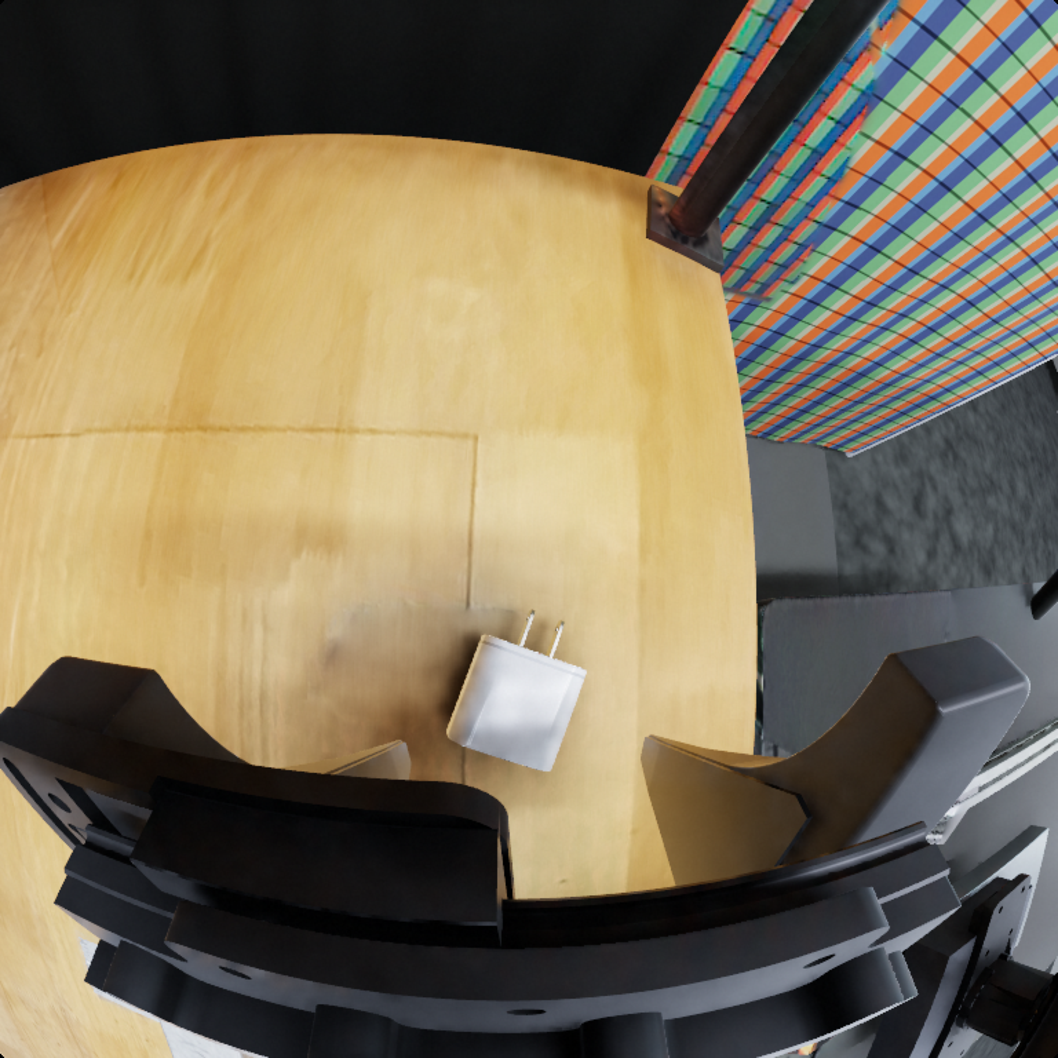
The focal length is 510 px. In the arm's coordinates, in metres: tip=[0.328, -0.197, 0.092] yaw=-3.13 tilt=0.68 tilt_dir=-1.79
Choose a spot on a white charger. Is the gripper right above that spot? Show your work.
White charger: pixel (492, 714)
Spot straight below the gripper: (508, 733)
Offset right in the picture: about -0.006 m
Offset up in the picture: about 0.008 m
Picture right, in the arm's axes = (cos(yaw), sin(yaw)) = (cos(-3.13), sin(-3.13)) = (-1.000, -0.012)
Picture up, in the arm's axes = (-sin(yaw), cos(yaw)) = (0.012, -1.000)
Move = offset right * picture right + offset up * picture up = -0.006 * (-1.000, -0.012) + 0.008 * (0.012, -1.000) = (0.006, -0.008) m
Goal = tip + move = (0.328, -0.197) + (0.006, -0.008) = (0.334, -0.205) m
Length of the move = sqrt(0.006^2 + (-0.008)^2) = 0.010 m
Lined up (within 0.02 m)? 0.010 < 0.02, so yes
